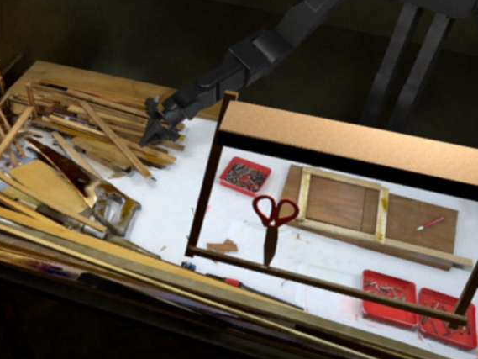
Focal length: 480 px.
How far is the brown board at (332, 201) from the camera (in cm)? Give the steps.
Physical size ~ 14.4 cm
Edge pixels: (307, 196), (362, 208)
Size in the image = sqrt((362 - 307)**2 + (208 - 196)**2) = 56 px
Depth = focal length * physical size / size in the image = 480 * 14.4 / 56 = 123.4 cm
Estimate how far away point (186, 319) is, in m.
1.040
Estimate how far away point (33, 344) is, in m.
1.782
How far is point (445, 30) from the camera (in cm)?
137.5
